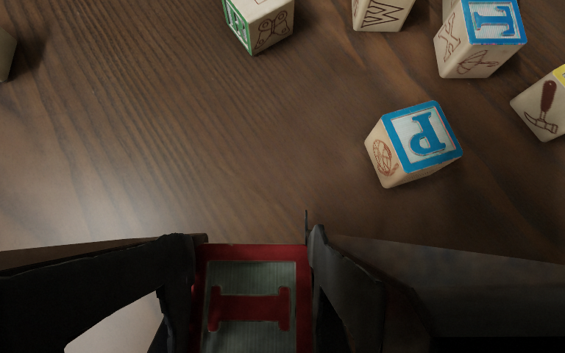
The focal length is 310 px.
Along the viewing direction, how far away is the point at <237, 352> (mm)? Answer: roughly 71 mm
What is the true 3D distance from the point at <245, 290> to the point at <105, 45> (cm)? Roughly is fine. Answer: roughly 19 cm
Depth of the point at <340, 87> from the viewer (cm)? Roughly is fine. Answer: roughly 18 cm
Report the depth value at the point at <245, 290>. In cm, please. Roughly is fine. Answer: roughly 8 cm
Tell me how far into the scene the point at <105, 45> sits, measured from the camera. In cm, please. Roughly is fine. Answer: roughly 19 cm
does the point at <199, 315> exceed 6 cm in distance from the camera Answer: yes
